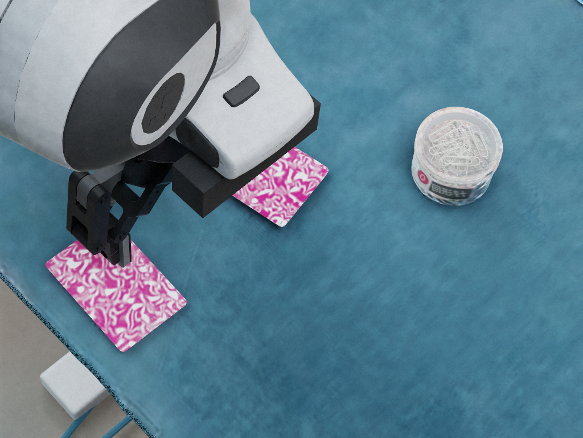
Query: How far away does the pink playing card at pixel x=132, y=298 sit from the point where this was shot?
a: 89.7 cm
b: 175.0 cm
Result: a: 89.7 cm
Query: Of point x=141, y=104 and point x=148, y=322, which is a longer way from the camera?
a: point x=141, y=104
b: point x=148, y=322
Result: b: point x=148, y=322
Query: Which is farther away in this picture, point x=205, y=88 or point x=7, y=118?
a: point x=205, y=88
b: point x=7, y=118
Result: a: point x=205, y=88
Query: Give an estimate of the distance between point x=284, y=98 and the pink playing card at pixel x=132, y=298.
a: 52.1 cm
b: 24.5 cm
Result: b: 24.5 cm
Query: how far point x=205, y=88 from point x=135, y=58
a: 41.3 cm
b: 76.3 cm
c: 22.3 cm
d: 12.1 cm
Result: d: 12.1 cm
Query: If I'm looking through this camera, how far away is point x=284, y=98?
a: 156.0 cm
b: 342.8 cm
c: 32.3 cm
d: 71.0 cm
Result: d: 71.0 cm
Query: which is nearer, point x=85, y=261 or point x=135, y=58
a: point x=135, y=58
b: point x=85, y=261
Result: a: point x=135, y=58
